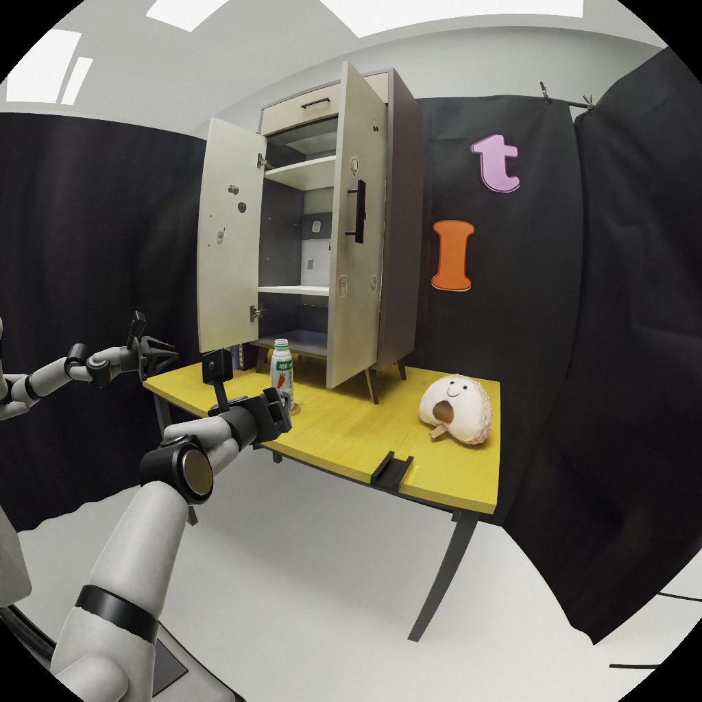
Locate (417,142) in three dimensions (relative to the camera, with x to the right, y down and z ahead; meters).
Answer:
(0.234, -0.732, 0.873)

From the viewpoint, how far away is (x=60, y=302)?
90.8cm

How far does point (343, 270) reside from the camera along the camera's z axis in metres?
0.625

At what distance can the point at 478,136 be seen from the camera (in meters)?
0.961

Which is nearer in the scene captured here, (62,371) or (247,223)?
(62,371)

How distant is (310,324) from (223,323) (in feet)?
1.458

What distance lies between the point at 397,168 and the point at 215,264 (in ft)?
2.046

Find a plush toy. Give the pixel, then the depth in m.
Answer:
[471, 412], 0.660 m

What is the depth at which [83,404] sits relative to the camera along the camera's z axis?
3.453 feet

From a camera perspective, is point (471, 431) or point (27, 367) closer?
point (471, 431)

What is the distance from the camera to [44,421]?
86.7 cm

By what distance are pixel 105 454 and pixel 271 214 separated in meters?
1.444

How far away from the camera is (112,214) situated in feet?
3.428

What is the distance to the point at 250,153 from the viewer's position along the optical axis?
86.6cm

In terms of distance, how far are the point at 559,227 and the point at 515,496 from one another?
3.866 ft

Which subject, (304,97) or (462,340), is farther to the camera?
(462,340)

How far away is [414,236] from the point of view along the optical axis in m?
0.949

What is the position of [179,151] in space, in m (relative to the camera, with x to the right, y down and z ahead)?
(-0.963, -1.120, 1.252)
